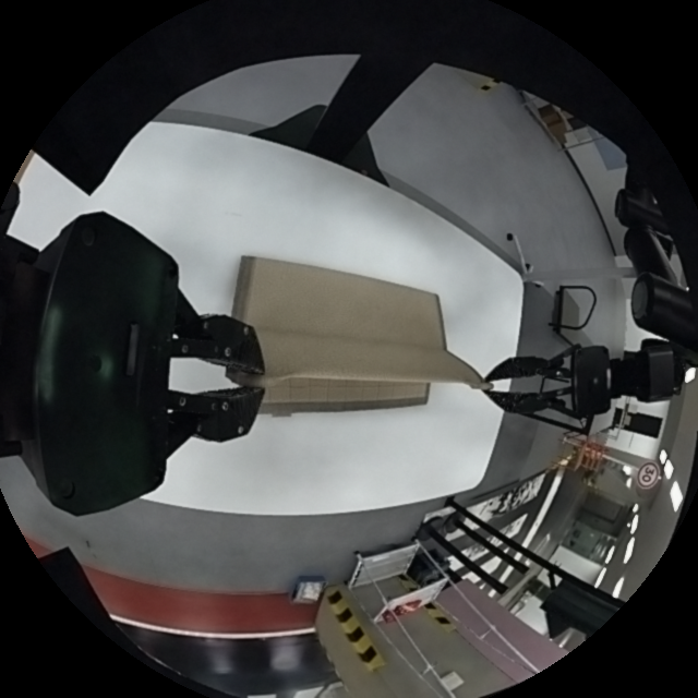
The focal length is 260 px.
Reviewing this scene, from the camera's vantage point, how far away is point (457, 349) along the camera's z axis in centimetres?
49.1

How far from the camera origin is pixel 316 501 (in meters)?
0.39

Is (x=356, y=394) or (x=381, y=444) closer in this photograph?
(x=356, y=394)

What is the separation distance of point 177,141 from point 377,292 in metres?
0.41

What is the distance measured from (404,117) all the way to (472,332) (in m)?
1.74

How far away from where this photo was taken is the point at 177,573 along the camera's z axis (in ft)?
3.05

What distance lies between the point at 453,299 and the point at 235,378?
1.408ft

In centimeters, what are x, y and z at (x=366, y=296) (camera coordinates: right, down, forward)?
(2.7, -7.8, 37.6)

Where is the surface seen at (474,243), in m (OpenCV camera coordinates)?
(0.280, -0.234, 0.496)

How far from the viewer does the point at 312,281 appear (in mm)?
343

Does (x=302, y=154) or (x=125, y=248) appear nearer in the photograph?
(x=125, y=248)

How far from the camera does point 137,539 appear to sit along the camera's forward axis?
83.7 centimetres

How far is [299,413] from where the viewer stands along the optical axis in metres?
0.37

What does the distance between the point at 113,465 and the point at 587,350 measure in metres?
0.38

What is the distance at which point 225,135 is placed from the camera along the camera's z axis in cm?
27.5

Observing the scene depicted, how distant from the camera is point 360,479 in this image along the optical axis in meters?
0.42

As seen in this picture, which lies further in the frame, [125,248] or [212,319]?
[212,319]
